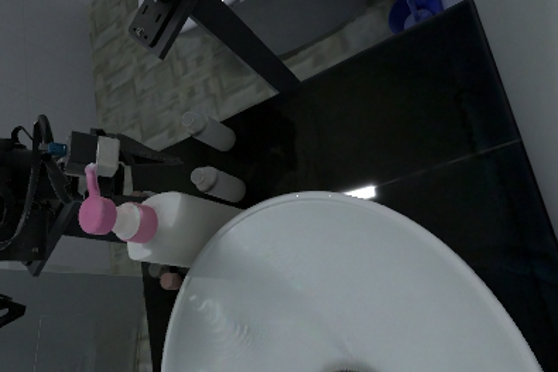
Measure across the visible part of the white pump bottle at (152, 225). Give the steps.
True size ~ 7.0 cm
Edges: (142, 261), (163, 192)
Size in pixels = sqrt((163 - 142)**2 + (261 - 192)**2) = 72 px
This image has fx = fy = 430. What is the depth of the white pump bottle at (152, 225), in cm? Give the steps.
Distance = focal length * true size / size in pixels = 430 * 7.0 / 72 = 41.8 cm
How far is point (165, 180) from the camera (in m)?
0.66
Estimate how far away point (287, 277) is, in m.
0.44
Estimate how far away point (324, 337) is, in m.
0.46
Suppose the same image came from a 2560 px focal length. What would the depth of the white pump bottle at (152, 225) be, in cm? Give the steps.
Distance = focal length * true size / size in pixels = 2560 * 7.0 / 72 = 248.9 cm
